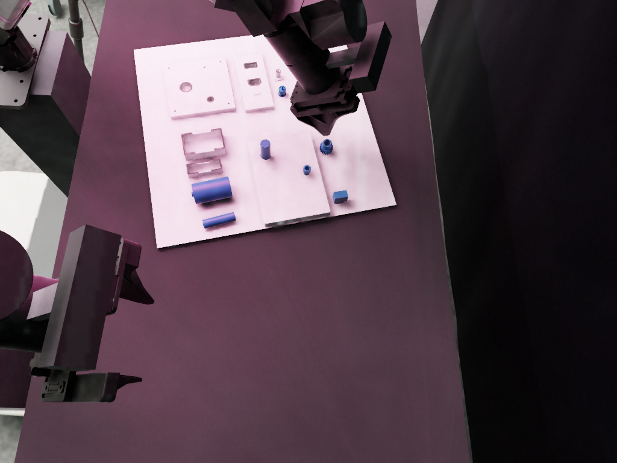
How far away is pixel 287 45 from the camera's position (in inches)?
22.65

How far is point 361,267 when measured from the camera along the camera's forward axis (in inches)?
28.84

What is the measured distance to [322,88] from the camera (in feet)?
2.07

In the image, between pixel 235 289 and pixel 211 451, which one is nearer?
pixel 211 451

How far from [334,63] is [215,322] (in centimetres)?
39.5

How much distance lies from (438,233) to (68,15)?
1903 millimetres

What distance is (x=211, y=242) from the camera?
0.73m

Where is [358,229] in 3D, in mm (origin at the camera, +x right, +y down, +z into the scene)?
(80, -3, 756)

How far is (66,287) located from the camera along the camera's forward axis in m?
0.30

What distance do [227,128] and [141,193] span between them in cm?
17.8

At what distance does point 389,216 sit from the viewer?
767 mm

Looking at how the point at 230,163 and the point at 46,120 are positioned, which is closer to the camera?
the point at 230,163

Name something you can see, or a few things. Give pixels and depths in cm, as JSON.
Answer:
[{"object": "thin blue cylinder", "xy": [205, 222], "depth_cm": 72.0}, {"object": "large blue cylinder", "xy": [209, 187], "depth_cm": 72.2}]

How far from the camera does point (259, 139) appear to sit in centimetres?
79.5

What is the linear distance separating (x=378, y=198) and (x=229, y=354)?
1.109 feet

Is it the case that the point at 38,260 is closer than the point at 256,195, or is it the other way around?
the point at 256,195

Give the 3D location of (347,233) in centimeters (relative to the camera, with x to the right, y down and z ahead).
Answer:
(6.2, 0.2, 75.2)

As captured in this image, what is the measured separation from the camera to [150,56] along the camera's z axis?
2.760 feet
